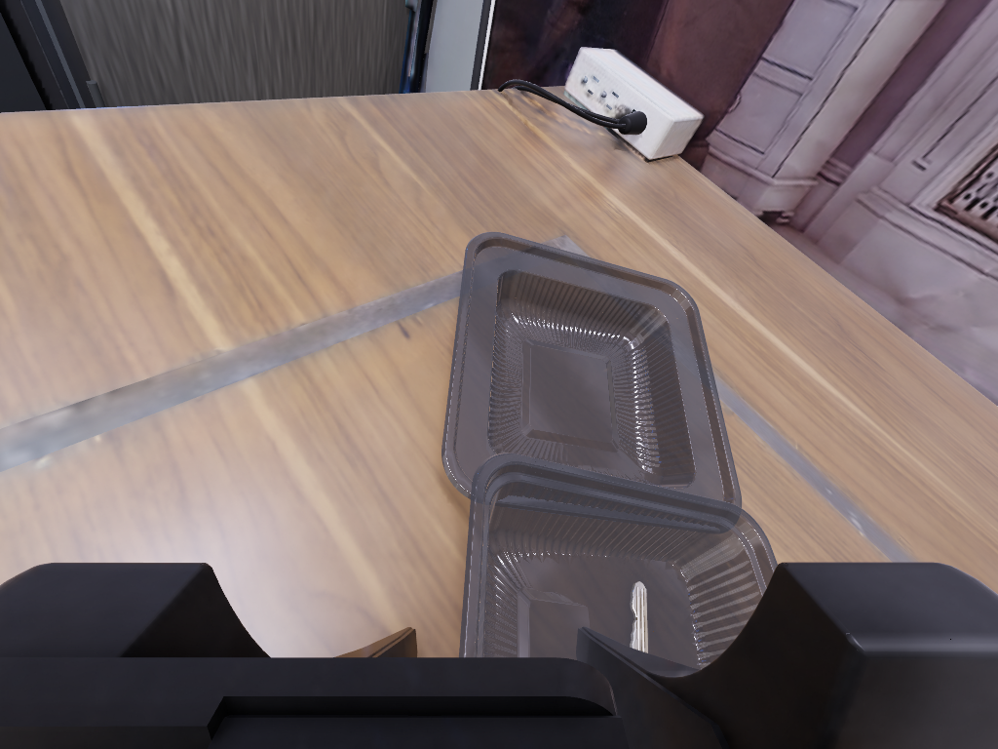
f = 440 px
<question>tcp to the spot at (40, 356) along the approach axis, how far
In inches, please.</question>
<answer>2.8</answer>
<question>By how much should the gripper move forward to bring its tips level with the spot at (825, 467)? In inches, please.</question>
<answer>5.8</answer>
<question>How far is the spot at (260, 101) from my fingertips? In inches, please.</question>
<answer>15.3</answer>
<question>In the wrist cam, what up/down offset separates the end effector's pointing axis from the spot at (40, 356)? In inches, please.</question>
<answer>2.8 up</answer>
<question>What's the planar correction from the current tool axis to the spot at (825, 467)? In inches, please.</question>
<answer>8.4 right; 1.1 down</answer>
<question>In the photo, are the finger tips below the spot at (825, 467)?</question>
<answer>yes</answer>
